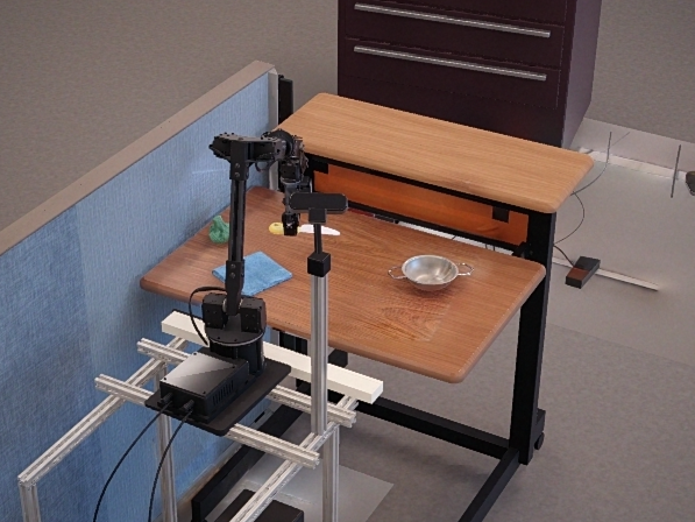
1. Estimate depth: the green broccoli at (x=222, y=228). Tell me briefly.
Roughly 275 centimetres.
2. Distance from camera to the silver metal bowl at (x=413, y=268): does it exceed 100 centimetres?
Yep
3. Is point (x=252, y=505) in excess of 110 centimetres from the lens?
Yep
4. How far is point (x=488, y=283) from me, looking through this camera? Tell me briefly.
Looks like 267 centimetres.
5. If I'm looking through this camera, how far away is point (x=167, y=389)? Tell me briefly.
Maybe 231 centimetres.
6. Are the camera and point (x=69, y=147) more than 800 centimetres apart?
Nope
